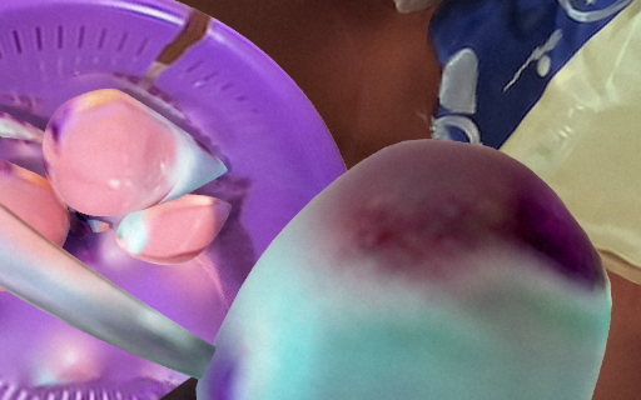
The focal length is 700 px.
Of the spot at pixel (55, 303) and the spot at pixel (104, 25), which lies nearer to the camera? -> the spot at pixel (55, 303)
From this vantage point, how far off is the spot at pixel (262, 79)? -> about 352 mm
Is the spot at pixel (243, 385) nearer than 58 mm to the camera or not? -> no
